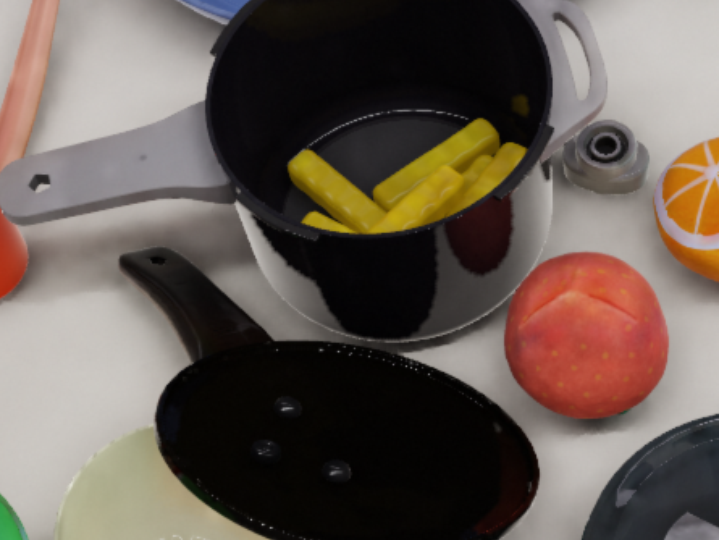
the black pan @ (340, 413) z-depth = 0.637 m.
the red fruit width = 0.053 m.
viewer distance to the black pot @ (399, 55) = 0.710 m.
